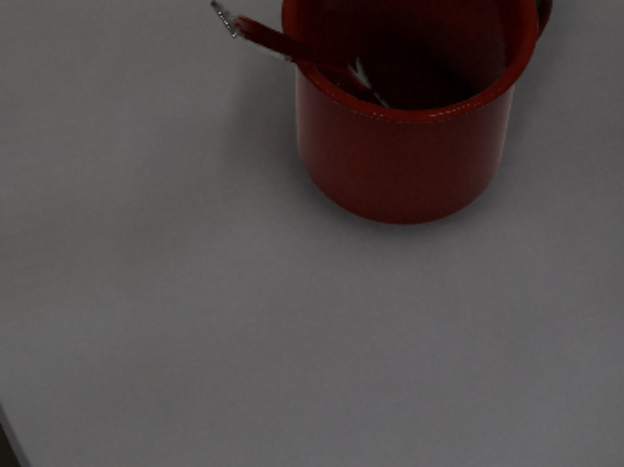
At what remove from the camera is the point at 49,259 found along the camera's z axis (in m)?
0.79

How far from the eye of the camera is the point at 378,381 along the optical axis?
0.76 m

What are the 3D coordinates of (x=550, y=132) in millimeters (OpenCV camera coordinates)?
(93, -39, 824)

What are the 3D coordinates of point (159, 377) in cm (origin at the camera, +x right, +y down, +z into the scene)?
(-5.5, 5.2, 76.4)

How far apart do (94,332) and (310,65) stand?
12.9cm

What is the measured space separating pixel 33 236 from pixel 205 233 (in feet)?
0.21

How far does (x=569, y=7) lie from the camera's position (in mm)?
858

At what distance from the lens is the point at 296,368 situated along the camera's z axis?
0.77 metres

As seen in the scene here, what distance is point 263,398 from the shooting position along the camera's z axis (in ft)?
2.49

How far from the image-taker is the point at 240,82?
32.86 inches

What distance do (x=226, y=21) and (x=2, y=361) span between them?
6.49 inches

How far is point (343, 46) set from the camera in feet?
2.68

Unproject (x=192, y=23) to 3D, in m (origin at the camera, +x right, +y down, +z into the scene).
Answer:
(-0.048, -0.085, 0.850)

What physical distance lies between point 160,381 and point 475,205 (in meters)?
0.14

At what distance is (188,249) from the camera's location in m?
0.79

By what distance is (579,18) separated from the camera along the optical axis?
2.805 ft

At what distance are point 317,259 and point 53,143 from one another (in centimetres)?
11.4
